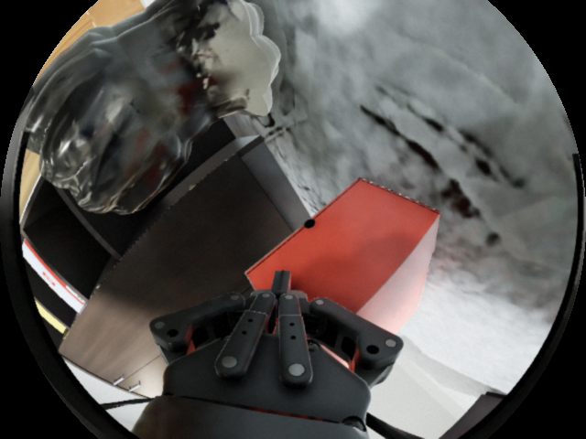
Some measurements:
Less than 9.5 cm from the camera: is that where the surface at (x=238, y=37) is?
no
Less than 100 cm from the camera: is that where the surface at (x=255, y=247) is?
yes
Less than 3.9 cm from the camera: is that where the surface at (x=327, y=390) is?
no
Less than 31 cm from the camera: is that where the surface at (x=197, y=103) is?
yes
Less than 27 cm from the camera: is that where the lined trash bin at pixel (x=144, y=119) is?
yes
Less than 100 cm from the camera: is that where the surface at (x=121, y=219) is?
yes
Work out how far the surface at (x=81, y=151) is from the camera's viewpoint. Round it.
9 cm
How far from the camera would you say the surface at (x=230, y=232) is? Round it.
47 cm
